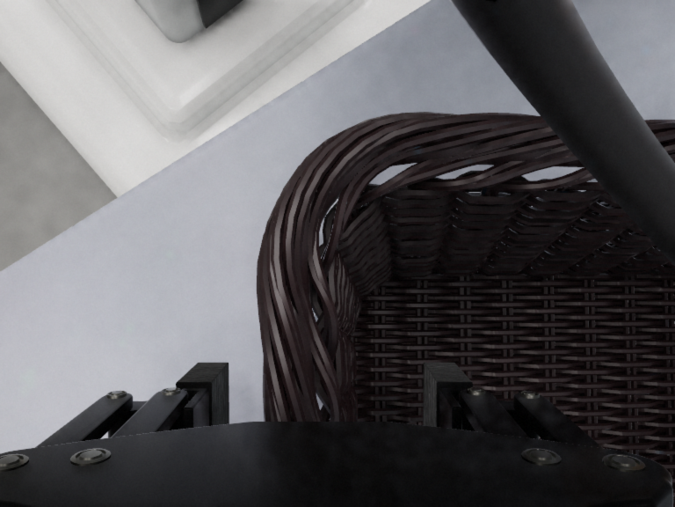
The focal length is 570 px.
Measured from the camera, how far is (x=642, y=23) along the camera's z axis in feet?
0.864

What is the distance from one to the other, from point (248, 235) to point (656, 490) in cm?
19.1

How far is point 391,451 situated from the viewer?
0.258ft

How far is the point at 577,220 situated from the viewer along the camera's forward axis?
189 mm

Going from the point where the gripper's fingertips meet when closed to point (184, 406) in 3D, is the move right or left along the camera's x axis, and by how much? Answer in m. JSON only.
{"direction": "left", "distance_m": 0.028}

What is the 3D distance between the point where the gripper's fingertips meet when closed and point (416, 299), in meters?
0.105

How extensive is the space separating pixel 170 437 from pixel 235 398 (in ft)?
0.509

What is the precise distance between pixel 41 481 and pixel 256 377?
169mm

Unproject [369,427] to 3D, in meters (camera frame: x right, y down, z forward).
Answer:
(0.005, 0.027, 0.088)

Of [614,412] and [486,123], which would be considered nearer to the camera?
[486,123]

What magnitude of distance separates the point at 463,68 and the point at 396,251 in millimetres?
100

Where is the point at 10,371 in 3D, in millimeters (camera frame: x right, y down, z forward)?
(-129, 47, 226)

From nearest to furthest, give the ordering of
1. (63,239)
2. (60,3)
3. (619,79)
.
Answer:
(63,239)
(619,79)
(60,3)

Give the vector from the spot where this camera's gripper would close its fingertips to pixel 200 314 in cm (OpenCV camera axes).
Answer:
(-5.3, -1.1, 9.2)

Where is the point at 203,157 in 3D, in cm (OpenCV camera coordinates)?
(-5.6, -4.0, 23.9)

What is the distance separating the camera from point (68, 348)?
9.02 inches

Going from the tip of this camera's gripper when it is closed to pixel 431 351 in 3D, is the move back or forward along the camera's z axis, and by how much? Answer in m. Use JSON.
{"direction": "forward", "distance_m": 0.098}

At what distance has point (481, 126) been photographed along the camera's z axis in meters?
0.147

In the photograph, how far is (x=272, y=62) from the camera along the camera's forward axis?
680 millimetres

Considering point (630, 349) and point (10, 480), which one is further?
point (630, 349)

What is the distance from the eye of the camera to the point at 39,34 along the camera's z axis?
0.668 meters

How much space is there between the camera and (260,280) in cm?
14.3

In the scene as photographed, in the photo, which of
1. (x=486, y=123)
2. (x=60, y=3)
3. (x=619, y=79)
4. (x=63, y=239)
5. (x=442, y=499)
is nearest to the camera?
(x=442, y=499)

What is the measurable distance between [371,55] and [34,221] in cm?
86.8

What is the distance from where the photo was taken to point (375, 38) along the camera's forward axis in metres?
0.249

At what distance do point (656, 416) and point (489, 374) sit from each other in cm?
7.8

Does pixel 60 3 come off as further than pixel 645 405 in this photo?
Yes
